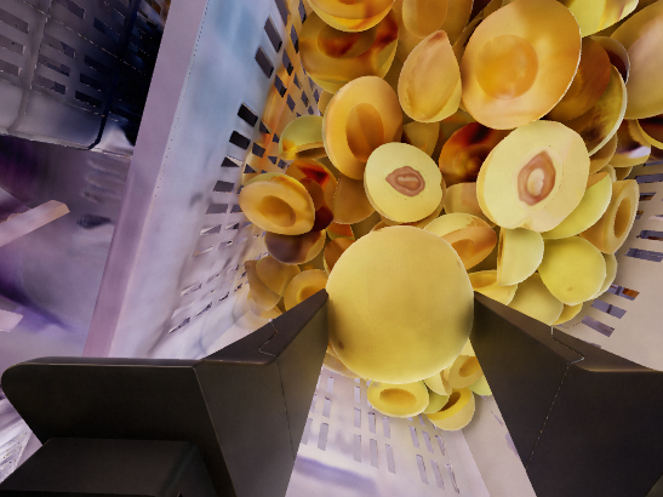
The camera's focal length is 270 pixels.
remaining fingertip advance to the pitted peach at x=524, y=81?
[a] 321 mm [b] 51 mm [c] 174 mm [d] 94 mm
[d]
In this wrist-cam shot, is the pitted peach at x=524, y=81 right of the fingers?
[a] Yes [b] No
[a]
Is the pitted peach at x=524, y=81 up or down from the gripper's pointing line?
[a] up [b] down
[a]
